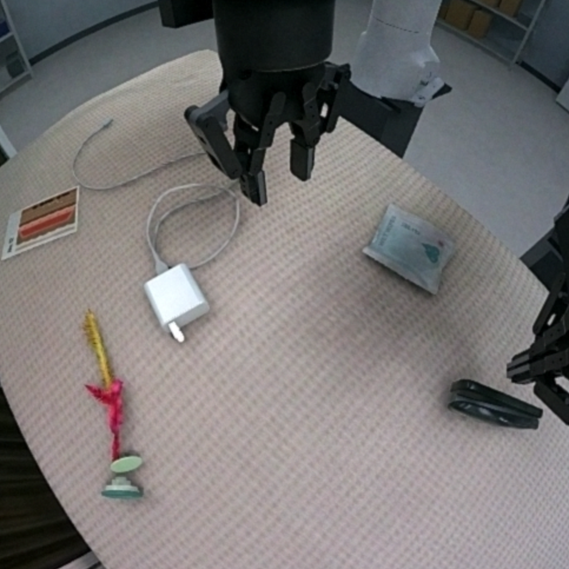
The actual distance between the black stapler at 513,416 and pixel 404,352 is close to 13.8 cm.
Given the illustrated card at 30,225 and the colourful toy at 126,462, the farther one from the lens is the illustrated card.
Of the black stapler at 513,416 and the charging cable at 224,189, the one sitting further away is the charging cable.
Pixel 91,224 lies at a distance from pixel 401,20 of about 55.0 cm.
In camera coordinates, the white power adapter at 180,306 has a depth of 30.8 cm.
